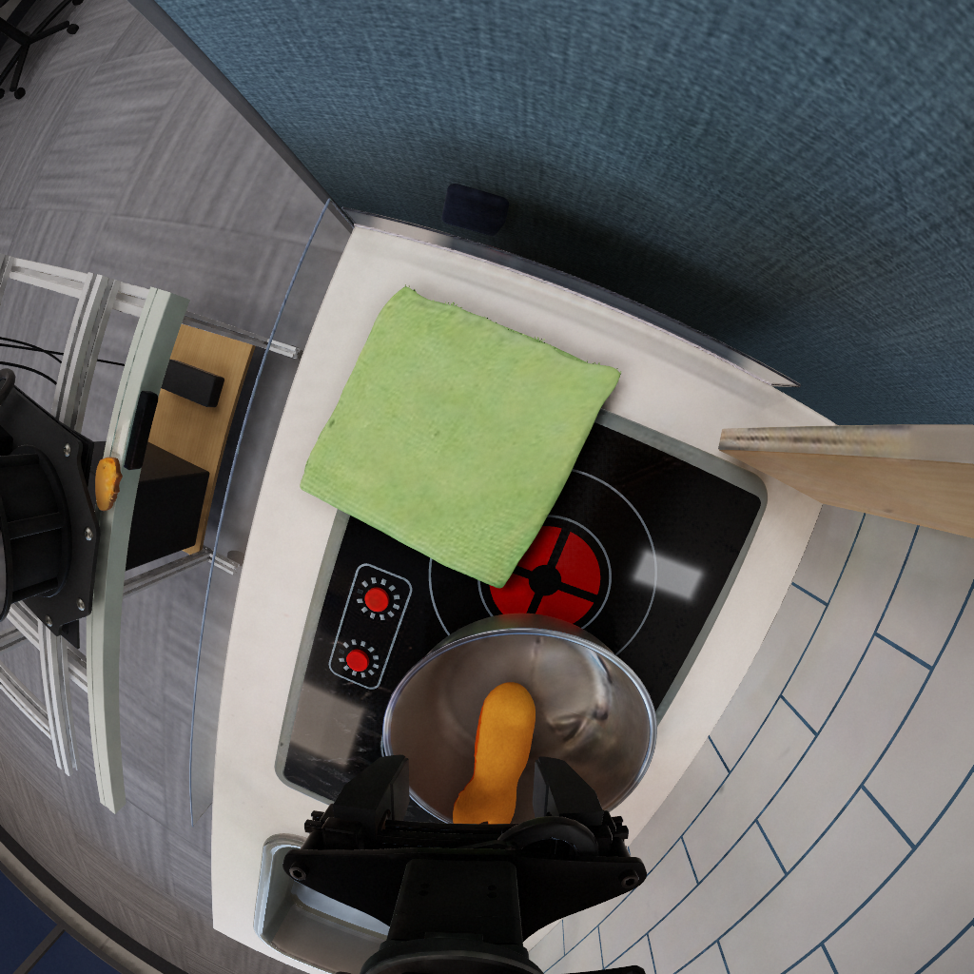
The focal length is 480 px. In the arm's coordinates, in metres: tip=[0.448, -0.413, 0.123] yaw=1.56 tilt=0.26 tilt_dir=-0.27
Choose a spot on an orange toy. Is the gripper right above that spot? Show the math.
Orange toy: at (505, 721)
Spot straight below the gripper: (478, 731)
Offset right in the picture ~ 0.012 m
Offset up in the picture ~ 0.005 m
Picture right, in the arm's axes = (cos(yaw), sin(yaw)) = (cos(1.56), sin(1.56)) = (0.011, 1.000)
Picture up, in the arm's axes = (-sin(yaw), cos(yaw)) = (-1.000, 0.011)
Move = offset right * picture right + offset up * picture up = 0.012 * (0.011, 1.000) + 0.005 * (-1.000, 0.011) = (-0.005, 0.012) m
Goal = tip + move = (0.448, -0.413) + (-0.005, 0.012) = (0.443, -0.401) m
Distance to move = sqrt((-0.005)**2 + 0.012**2) = 0.013 m
Lined up (within 0.02 m)? 0.013 < 0.02, so yes
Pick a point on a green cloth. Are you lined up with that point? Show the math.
Green cloth: at (482, 465)
Spot straight below the gripper: (478, 731)
Offset right in the picture ~ 0.000 m
Offset up in the picture ~ 0.120 m
Picture right, in the arm's axes = (cos(yaw), sin(yaw)) = (cos(1.56), sin(1.56)) = (0.011, 1.000)
Picture up, in the arm's axes = (-sin(yaw), cos(yaw)) = (-1.000, 0.011)
Move = offset right * picture right + offset up * picture up = 0.000 * (0.011, 1.000) + 0.120 * (-1.000, 0.011) = (-0.120, 0.001) m
Goal = tip + move = (0.448, -0.413) + (-0.120, 0.001) = (0.328, -0.412) m
Distance to move = sqrt((-0.120)**2 + 0.001**2) = 0.120 m
Lined up (within 0.02 m)? 0.120 >= 0.02, so no
